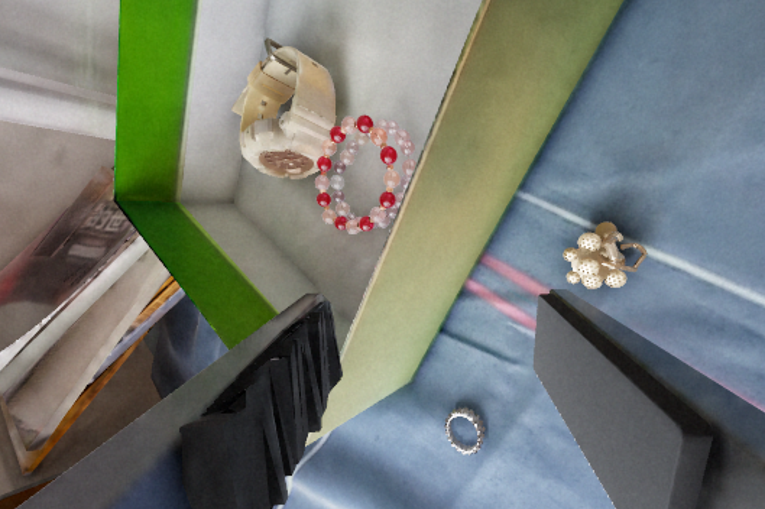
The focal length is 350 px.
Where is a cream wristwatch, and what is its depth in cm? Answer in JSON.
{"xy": [284, 143], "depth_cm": 17.3}
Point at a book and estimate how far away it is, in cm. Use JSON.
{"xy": [58, 389], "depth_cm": 28.0}
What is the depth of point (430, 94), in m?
0.161
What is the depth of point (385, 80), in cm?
17.4
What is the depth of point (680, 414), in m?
0.036
